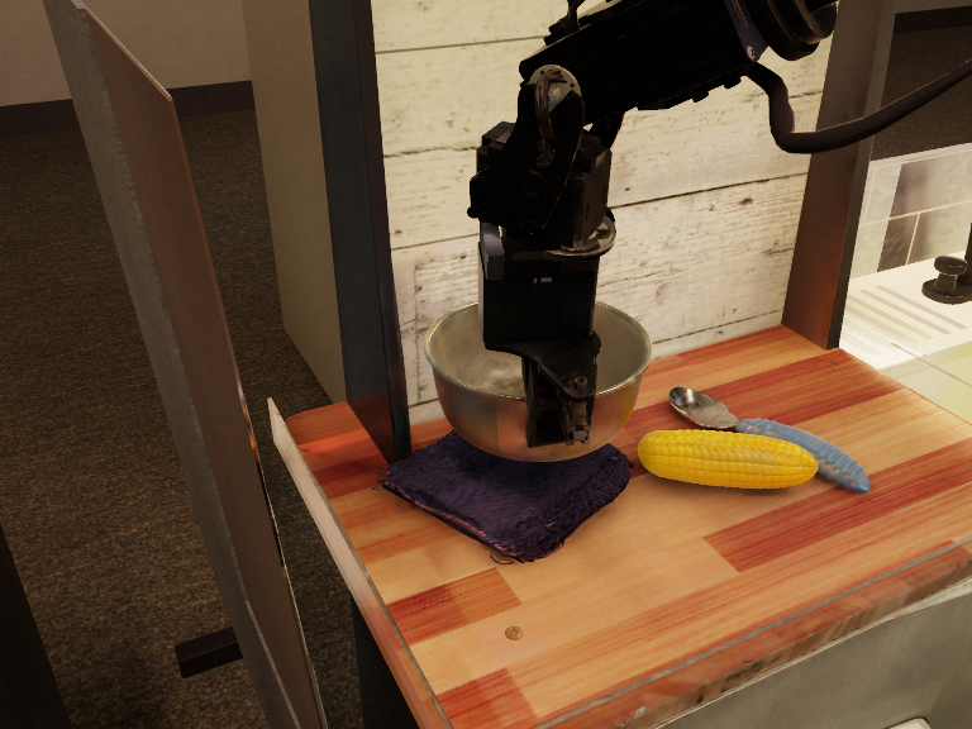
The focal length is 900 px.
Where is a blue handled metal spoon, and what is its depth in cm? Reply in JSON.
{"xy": [847, 475], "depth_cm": 49.9}
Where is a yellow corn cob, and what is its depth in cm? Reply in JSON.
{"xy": [686, 460], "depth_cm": 49.1}
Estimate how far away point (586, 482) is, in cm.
47.7
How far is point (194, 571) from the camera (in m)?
1.20
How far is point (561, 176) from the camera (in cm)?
31.8
